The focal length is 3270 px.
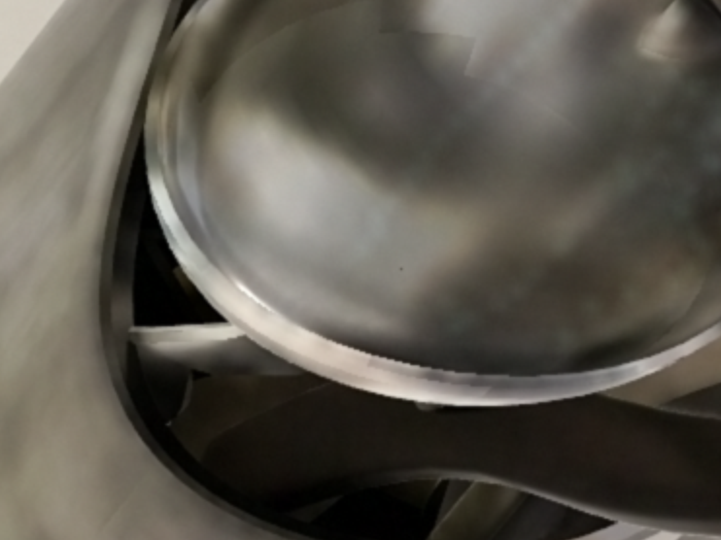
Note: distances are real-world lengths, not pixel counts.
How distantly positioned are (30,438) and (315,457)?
0.044 metres

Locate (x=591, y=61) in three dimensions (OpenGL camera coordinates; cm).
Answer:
(2.3, 2.0, -31.8)

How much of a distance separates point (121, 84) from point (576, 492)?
0.393 ft

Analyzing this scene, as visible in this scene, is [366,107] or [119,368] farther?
[119,368]

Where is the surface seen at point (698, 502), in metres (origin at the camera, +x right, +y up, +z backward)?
(0.036, -0.025, -0.352)

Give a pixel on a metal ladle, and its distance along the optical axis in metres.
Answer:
[455, 243], 0.330 metres

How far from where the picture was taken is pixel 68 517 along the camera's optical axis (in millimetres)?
422

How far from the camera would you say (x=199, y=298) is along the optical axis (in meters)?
0.555

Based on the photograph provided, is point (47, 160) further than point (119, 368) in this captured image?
Yes

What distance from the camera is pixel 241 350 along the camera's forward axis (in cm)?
37.4

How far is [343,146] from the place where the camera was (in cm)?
33.2

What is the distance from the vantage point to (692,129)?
0.315m

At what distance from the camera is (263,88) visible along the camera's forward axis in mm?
332

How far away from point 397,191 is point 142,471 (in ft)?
0.290

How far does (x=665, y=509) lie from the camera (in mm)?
357

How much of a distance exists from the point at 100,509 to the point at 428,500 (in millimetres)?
132

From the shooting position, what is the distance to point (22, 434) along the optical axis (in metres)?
0.433
